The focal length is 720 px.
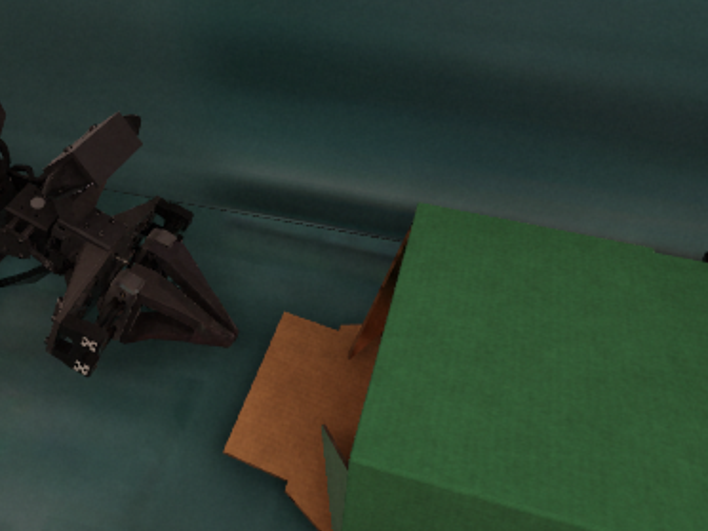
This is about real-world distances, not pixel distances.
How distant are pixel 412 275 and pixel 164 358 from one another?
8.55 inches

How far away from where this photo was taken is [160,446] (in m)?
0.508

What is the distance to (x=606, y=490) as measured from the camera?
37.3 cm

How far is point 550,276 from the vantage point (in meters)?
0.486

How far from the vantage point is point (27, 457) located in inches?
19.29

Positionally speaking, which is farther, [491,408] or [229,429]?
[229,429]

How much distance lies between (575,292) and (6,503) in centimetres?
38.8

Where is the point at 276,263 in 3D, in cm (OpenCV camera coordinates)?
(-7.3, -0.4, 65.9)

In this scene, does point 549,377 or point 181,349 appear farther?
point 181,349

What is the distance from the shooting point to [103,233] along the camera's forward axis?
1.642 ft

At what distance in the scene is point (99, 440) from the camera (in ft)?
1.659

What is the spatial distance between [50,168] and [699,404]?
1.326ft

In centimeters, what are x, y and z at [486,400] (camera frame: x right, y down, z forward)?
(6.8, 7.0, 40.6)

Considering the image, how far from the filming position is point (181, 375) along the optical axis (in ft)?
1.818

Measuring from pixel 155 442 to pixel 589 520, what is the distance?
0.288 meters

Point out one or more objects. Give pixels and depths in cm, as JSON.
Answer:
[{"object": "gable box", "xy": [589, 507], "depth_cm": 36.6}]

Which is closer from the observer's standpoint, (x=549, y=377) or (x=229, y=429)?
(x=549, y=377)

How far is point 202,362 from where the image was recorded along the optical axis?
1.856 ft
